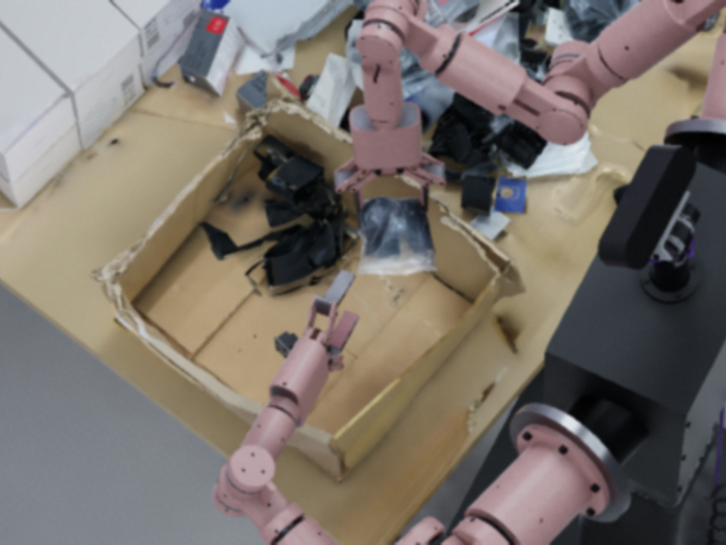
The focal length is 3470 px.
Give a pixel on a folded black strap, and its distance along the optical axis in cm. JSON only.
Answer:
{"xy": [301, 253], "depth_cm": 471.0}

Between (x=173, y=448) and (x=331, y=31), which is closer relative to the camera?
(x=331, y=31)

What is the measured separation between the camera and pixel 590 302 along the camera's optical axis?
3.952 meters

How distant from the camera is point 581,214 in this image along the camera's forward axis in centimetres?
478.2

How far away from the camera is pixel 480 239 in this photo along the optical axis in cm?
459.5

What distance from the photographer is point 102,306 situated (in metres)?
4.754

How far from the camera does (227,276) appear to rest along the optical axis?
4.744m

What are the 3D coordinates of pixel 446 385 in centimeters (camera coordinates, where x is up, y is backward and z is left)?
(-15.2, -468.8, -11.3)

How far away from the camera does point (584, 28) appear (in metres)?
4.863

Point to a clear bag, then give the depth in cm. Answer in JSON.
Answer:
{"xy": [383, 252], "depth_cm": 443.7}

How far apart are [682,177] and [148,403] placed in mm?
1827

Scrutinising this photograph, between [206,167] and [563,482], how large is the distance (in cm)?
92.8

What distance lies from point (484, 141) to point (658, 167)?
39.05 inches

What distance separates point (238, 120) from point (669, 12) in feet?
2.889

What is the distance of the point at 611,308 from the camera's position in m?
3.948

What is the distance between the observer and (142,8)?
4.753 m

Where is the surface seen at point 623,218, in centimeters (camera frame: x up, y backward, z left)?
(5.9, -380.1, -28.5)

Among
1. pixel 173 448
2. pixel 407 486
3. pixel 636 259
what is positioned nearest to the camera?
pixel 636 259

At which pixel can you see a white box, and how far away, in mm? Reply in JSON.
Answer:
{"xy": [26, 183], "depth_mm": 4780}
